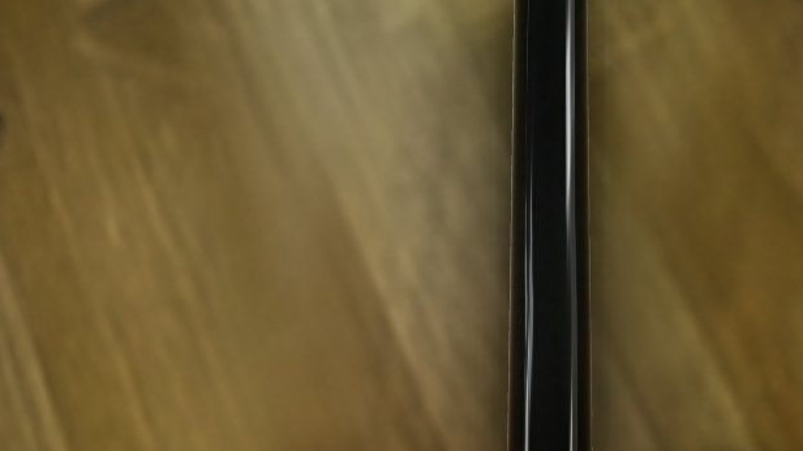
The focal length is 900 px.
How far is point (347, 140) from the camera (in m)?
0.137
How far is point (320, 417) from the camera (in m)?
0.132
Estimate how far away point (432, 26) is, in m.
0.138
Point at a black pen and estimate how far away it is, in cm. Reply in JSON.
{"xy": [546, 80], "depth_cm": 12.2}
